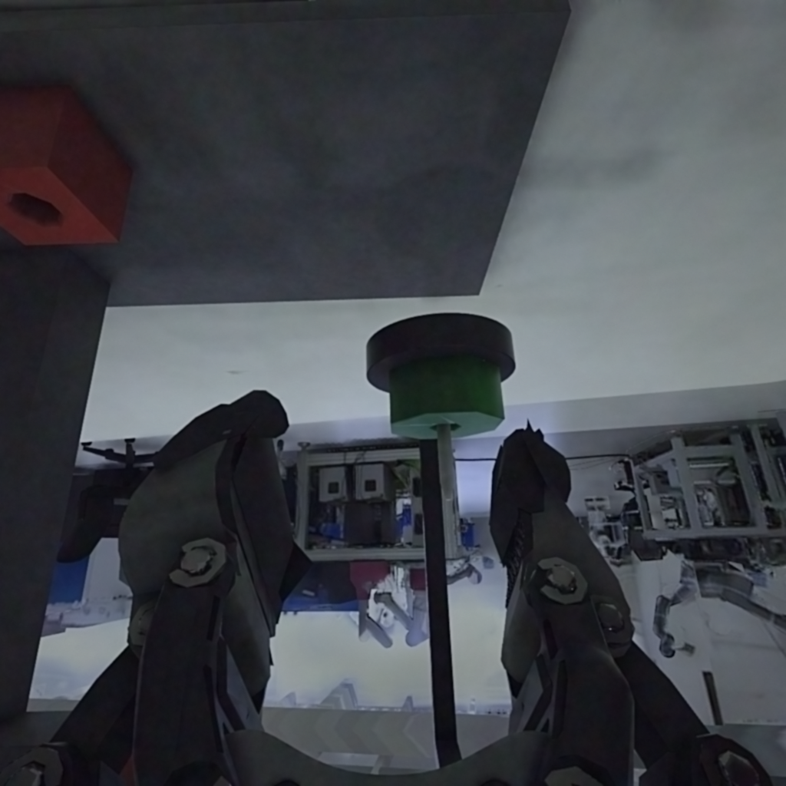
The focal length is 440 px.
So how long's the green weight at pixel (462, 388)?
3.9 centimeters
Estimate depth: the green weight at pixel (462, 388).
14.4 centimeters
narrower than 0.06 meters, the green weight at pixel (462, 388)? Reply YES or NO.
YES
